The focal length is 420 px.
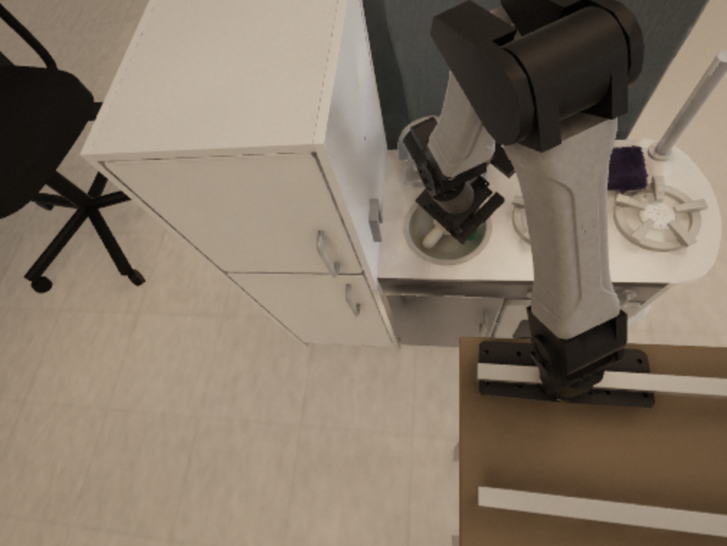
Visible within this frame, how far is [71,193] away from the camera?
1.397 meters

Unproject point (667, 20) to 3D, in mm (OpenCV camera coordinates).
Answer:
(455, -378, 628)

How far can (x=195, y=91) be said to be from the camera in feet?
1.609

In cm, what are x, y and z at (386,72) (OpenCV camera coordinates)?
(4.2, -36.4, 76.2)

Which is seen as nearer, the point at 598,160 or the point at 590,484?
the point at 598,160

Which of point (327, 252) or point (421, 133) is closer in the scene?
point (421, 133)

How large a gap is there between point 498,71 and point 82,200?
157.7cm

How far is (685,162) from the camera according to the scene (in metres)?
0.755

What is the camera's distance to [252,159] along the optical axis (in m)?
0.458

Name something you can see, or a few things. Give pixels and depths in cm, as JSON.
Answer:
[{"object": "white door", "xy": [238, 216], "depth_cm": 57.6}, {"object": "cupboard door", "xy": [429, 330], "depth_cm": 100.4}]

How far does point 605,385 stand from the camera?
19.48 inches

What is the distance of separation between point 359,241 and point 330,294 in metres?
0.239

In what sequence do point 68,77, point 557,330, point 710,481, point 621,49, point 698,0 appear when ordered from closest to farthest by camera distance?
1. point 621,49
2. point 557,330
3. point 710,481
4. point 698,0
5. point 68,77

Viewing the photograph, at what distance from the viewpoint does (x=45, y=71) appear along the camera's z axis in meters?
1.228

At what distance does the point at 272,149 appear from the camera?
0.439 metres

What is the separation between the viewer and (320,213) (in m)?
0.549

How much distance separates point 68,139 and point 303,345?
0.853 m

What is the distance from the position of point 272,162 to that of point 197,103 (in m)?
0.119
